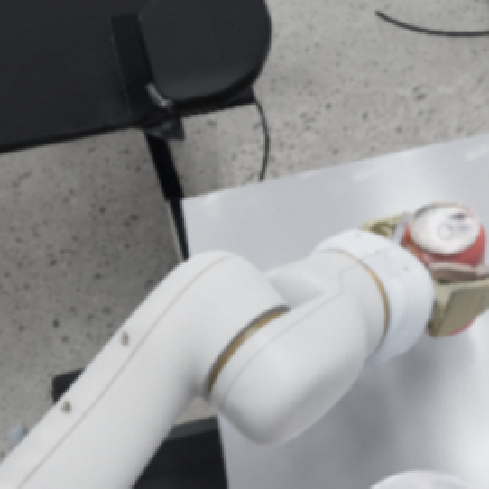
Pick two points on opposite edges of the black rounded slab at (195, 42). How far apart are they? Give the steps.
Real size ≈ 16.3 cm
Opposite edges: (146, 48), (272, 34)
Size in the image = √((272 - 146)² + (48 - 34)²) = 127 px
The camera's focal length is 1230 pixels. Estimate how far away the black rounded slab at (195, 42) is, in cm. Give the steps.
Depth = focal length · real size / size in the image = 1230 · 16.3 / 127 = 157.9 cm
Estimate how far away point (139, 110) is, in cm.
156.8
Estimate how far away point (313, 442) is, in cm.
101.4
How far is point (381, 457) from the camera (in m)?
1.002
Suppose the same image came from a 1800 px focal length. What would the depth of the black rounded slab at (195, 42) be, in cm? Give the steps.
Depth = focal length · real size / size in the image = 1800 · 16.3 / 127 = 231.0 cm
